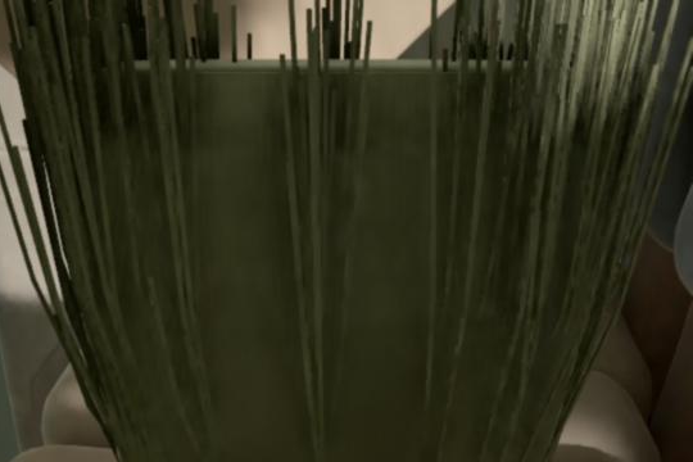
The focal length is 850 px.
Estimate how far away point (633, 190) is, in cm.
6.1
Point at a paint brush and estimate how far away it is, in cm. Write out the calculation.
Pixel: (399, 247)
Edge pixels: (24, 256), (637, 256)
Apparent span = 637 − 24 = 613 px
Physical span ≈ 4.5 cm
Depth = focal length × physical span / apparent span = 850 × 4.5 / 613 = 6.2 cm
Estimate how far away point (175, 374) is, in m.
0.07
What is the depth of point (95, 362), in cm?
6.9
